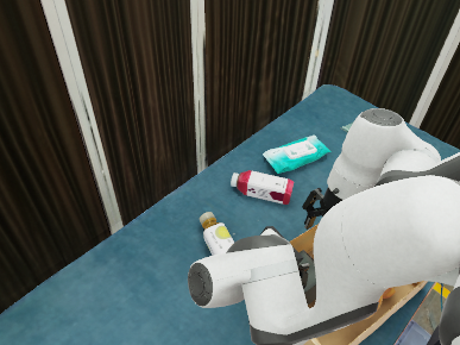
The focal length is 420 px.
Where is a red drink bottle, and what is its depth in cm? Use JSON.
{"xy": [254, 179], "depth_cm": 121.6}
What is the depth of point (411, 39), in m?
1.81
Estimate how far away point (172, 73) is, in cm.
147.4
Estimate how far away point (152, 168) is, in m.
1.64
